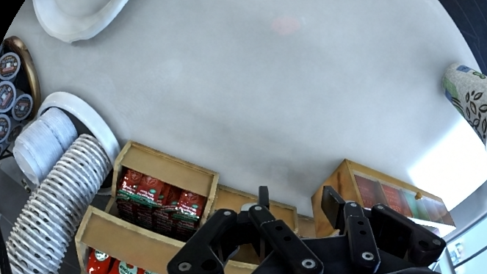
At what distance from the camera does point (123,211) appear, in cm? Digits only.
28.1
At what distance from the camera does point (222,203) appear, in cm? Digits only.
33.1
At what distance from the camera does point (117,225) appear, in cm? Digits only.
19.5
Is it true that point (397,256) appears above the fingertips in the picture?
no
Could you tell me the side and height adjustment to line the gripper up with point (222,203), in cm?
9.1 to the left and 8.0 down
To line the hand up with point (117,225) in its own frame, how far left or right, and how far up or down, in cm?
20.9 to the left and 5.3 down
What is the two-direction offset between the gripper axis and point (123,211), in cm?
26.7 to the left and 8.1 down
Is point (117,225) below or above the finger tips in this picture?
below
